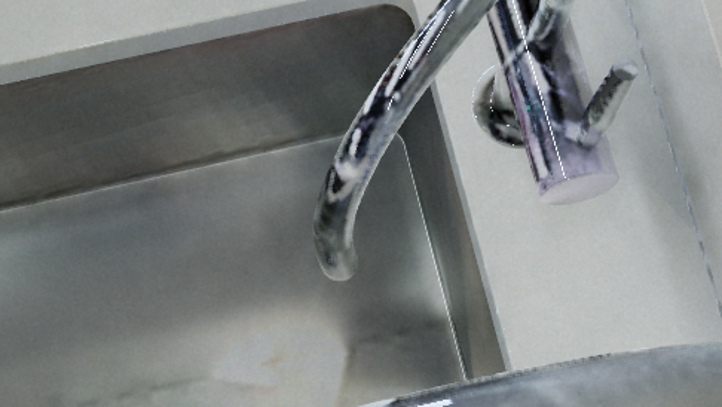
- sensor-to-pixel (456, 190) distance: 84.9 cm
- pixel (173, 2) camera range: 83.2 cm
- depth at pixel (5, 263): 96.7 cm
- pixel (676, 181) observed depth: 80.5 cm
- dist pixel (280, 388) to pixel (456, 190): 15.8 cm
- lens-to-pixel (280, 388) distance: 94.6 cm
- pixel (228, 195) depth from viewpoint: 97.9 cm
